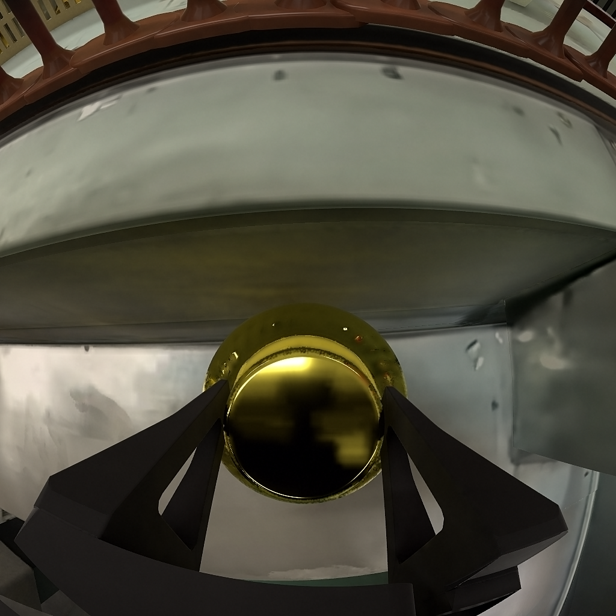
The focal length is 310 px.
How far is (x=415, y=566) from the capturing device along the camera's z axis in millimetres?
57

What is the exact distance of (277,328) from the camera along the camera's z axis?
143mm

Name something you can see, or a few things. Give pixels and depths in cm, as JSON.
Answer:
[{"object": "gold cup", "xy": [290, 394], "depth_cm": 8.7}]

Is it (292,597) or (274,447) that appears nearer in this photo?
(292,597)

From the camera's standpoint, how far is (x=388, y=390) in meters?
0.10

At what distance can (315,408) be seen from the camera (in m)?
0.09

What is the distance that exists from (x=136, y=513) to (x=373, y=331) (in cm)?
12.8

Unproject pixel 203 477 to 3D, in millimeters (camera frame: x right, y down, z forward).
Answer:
(-35, 57, 87)

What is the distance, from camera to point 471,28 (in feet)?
0.32

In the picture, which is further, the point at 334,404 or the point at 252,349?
the point at 252,349

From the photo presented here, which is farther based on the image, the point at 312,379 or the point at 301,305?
the point at 301,305

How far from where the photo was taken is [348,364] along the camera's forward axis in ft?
0.29

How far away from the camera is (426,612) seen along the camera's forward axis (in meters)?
0.04

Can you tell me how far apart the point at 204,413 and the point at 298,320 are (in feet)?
0.23

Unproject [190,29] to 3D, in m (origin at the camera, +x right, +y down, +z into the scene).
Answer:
(-0.059, -0.141, 0.100)

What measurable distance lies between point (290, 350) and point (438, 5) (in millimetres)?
201

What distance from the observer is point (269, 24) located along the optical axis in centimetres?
10.5

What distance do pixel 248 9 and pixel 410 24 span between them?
84 millimetres
